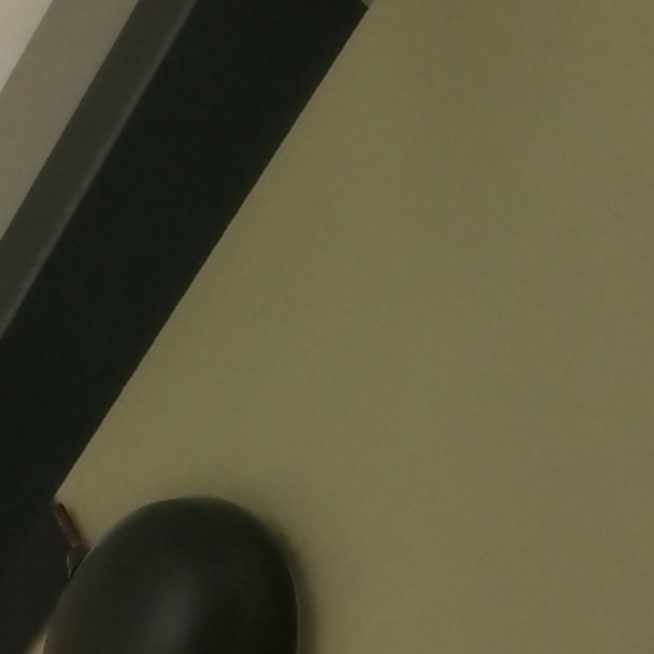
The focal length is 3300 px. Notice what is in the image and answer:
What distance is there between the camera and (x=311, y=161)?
2.751 feet

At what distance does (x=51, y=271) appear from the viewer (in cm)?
228.6

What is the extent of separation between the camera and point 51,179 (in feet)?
3.082

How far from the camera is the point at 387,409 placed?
783 millimetres

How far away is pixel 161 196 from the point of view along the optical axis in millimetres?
2206

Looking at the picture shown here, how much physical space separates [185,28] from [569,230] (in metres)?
1.513

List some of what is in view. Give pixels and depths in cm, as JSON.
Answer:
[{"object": "black rounded dome", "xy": [221, 607], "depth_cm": 77.4}]

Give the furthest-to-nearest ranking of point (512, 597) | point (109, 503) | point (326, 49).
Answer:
point (326, 49) → point (109, 503) → point (512, 597)

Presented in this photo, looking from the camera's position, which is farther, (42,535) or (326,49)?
(326,49)

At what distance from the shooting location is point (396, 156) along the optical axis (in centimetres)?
81.1

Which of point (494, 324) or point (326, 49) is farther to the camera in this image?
point (326, 49)

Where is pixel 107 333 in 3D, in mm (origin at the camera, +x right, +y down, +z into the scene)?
(-147, 4, 2207)

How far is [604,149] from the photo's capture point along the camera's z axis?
751 mm

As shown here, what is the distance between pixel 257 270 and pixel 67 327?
1415 millimetres

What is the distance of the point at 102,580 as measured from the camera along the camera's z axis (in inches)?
31.62

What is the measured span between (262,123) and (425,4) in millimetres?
1320

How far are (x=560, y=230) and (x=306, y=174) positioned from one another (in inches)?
4.11

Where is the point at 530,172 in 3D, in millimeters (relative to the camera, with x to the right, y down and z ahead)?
(47, -36, 769)
